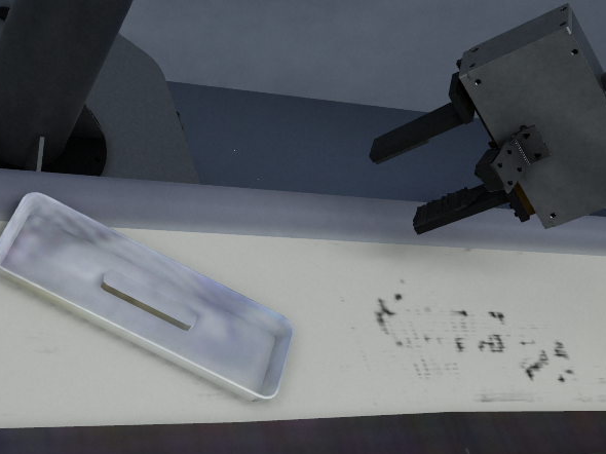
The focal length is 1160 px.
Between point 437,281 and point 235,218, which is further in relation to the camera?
point 437,281

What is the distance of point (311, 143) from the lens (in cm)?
234.4

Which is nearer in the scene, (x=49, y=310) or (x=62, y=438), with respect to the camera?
(x=62, y=438)

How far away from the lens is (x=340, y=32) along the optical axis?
2300 mm

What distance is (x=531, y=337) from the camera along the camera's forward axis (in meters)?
1.030

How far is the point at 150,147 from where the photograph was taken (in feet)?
5.381

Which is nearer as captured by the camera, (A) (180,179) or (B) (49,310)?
(B) (49,310)

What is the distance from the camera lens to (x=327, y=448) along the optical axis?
838mm

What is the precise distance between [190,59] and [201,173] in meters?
0.243

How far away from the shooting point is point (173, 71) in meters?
2.242

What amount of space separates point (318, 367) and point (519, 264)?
11.08 inches

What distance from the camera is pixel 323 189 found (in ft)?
7.446

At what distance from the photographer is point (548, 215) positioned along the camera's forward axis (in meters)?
0.880

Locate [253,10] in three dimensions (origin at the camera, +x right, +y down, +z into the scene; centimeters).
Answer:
(-9.4, -40.5, 217.7)

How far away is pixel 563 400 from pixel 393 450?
20.2cm

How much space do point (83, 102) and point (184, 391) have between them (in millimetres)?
725

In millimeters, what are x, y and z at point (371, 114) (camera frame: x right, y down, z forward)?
(146, -241, 2500)
